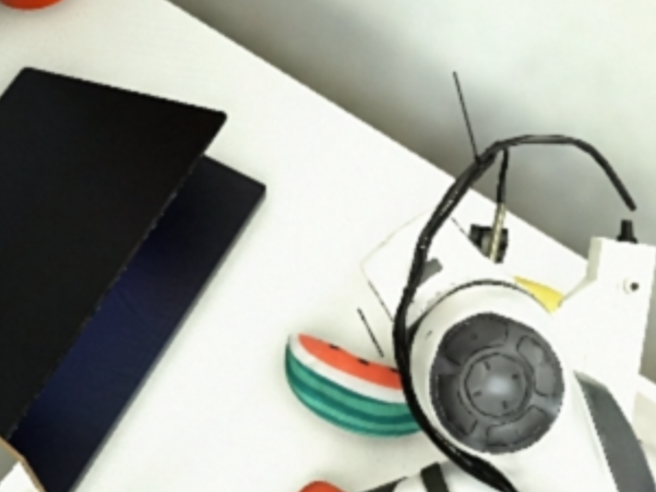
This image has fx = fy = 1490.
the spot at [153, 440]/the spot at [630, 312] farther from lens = the spot at [153, 440]
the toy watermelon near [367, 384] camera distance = 108.2 centimeters
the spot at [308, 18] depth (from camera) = 132.3 centimeters
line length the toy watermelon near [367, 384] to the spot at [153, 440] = 16.8 centimeters
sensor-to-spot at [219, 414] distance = 113.0 centimeters
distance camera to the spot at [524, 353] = 75.3 centimeters
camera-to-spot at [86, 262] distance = 108.1 centimeters
